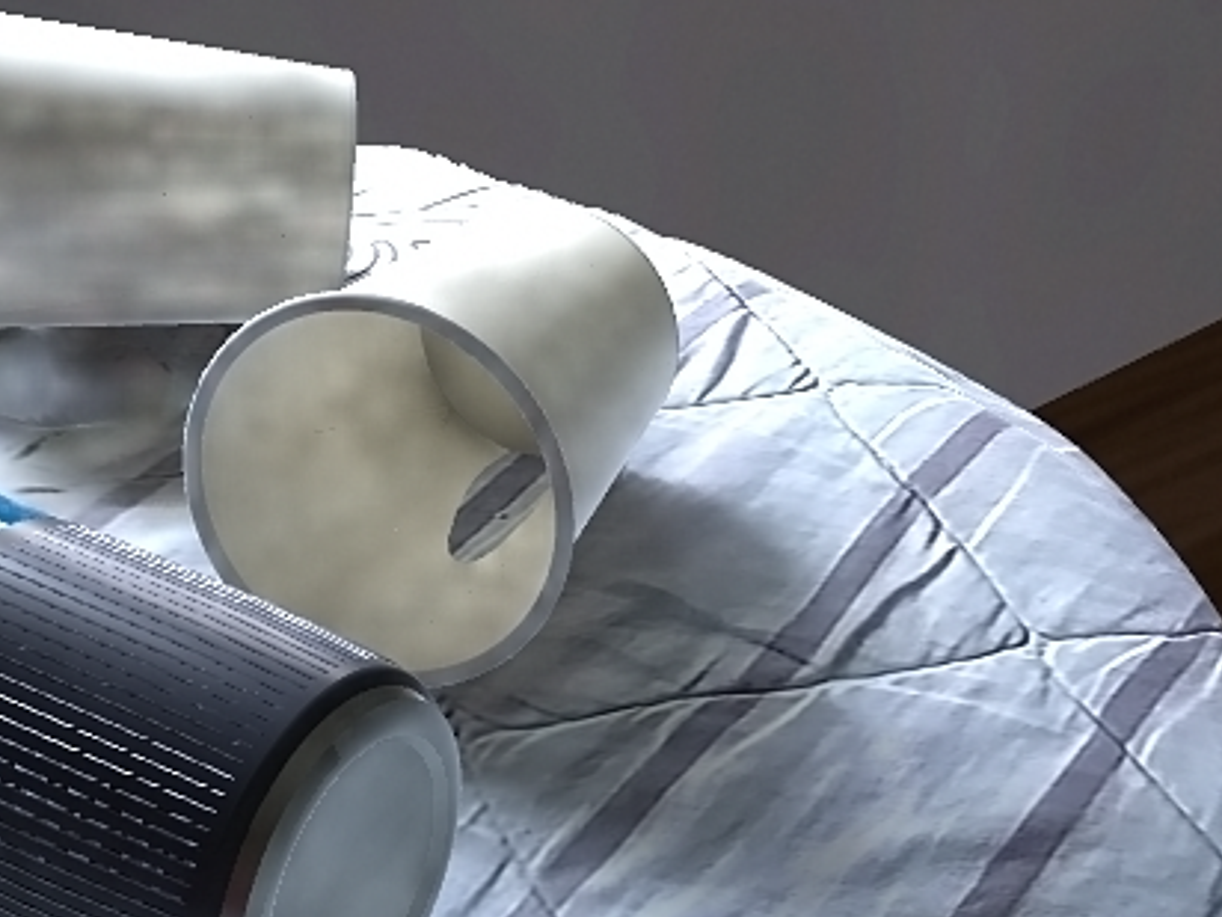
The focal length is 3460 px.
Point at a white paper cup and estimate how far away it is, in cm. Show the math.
Position in the image: (576, 327)
Edge pixels: (258, 317), (598, 501)
Apparent size = √((598 − 258)² + (501 − 317)²) = 387 px
Physical size ≈ 6.7 cm
Depth = focal length × physical size ÷ apparent size = 3460 × 6.7 ÷ 387 = 59.9 cm
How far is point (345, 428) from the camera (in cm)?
63.9
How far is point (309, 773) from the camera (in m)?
0.477
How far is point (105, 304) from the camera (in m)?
0.686
